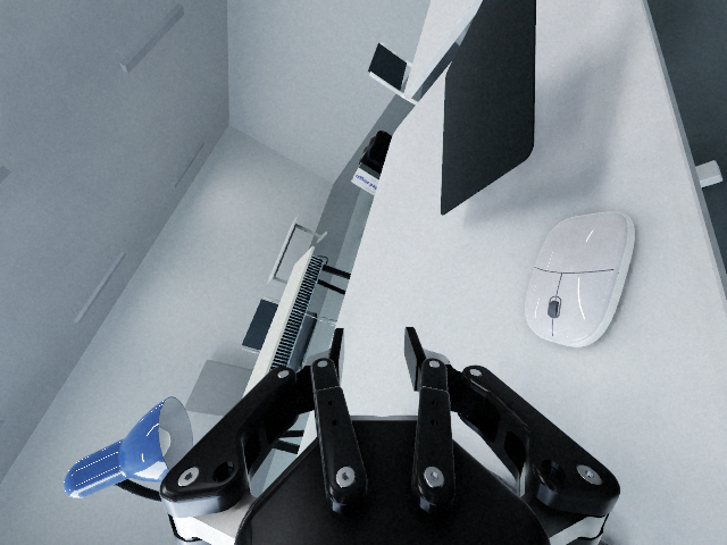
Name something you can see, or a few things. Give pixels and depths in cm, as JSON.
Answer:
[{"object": "white mouse", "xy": [557, 304], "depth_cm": 19.2}, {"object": "long cream slab", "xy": [297, 303], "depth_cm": 141.3}, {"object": "blue desk lamp", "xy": [118, 459], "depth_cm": 33.4}]

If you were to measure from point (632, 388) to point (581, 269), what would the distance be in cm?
8.3

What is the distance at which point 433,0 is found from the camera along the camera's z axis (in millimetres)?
1242

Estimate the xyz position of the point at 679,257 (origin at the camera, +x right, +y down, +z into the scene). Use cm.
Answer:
(20.7, -1.0, 16.0)

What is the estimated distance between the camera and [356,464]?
7.3cm

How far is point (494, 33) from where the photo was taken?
23.7 cm

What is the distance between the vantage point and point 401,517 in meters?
0.066

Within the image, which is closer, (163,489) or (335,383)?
(163,489)

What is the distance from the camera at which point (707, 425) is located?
0.421ft

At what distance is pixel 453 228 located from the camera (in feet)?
1.234

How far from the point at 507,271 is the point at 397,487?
0.252 metres

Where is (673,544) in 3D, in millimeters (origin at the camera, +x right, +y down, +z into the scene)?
(157, 138, 124)

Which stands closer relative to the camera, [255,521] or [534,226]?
[255,521]

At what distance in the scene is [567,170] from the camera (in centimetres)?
25.1

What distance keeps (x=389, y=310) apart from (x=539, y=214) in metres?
0.269

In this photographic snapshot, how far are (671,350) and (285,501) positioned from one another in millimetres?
224

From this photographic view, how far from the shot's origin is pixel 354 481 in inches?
2.76

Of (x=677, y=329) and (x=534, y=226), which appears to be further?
(x=534, y=226)
